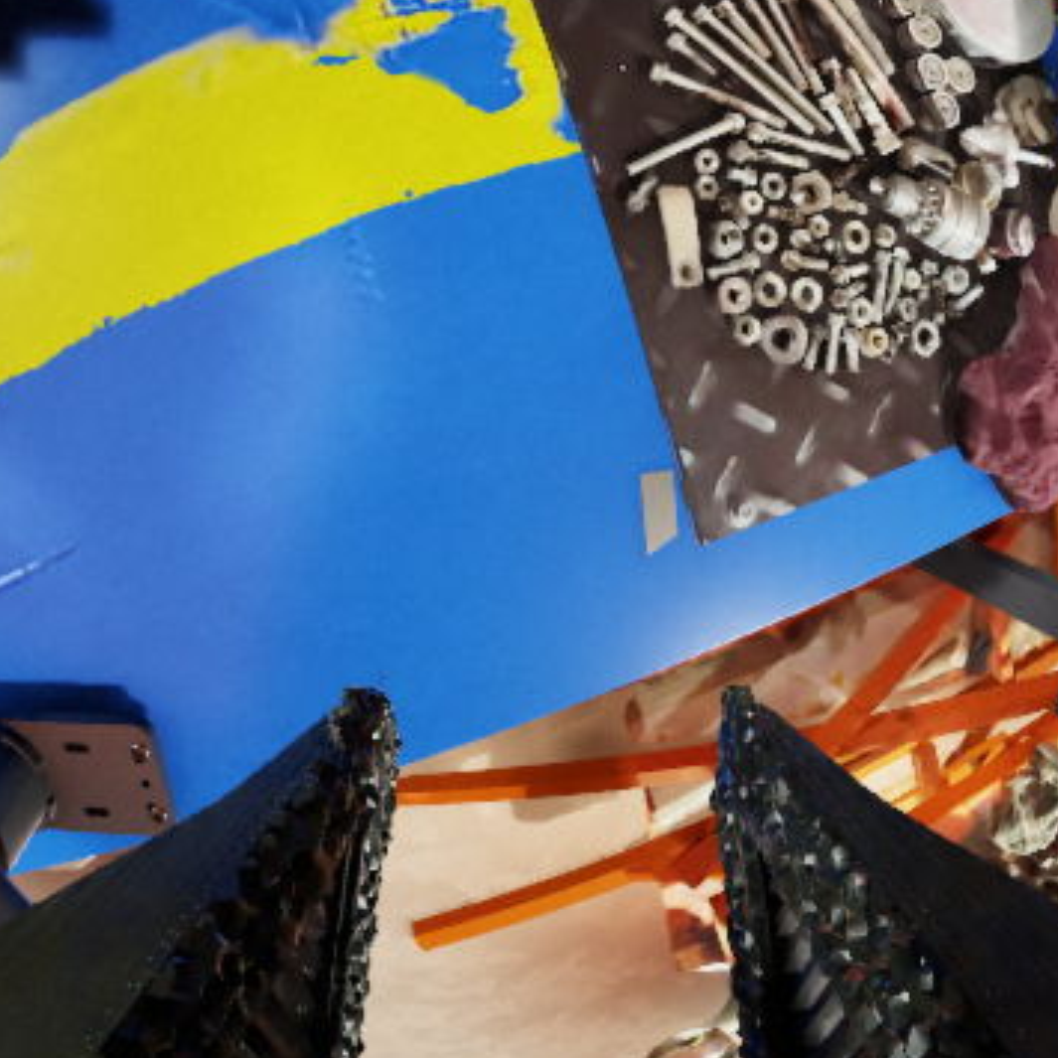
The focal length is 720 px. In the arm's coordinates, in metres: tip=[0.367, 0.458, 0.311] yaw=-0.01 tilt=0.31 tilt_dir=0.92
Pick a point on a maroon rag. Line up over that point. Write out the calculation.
Maroon rag: pixel (999, 418)
Going straight down, the gripper lands at: (458, 459)
Offset right in the picture ~ 0.278 m
Offset up in the picture ~ 0.028 m
Picture right, in the arm's axes = (cos(yaw), sin(yaw)) = (cos(-0.01), sin(-0.01)) = (1.000, -0.010)
Picture up, in the arm's axes = (-sin(yaw), cos(yaw)) = (0.010, 1.000)
Move = offset right * picture right + offset up * picture up = 0.278 * (1.000, -0.010) + 0.028 * (0.010, 1.000) = (0.278, 0.025) m
Goal = tip + move = (0.367, 0.458) + (0.278, 0.025) = (0.645, 0.483) m
Length of the move = sqrt(0.278**2 + 0.025**2) = 0.279 m
Lined up before moving (within 0.02 m)? 0.279 >= 0.02, so no
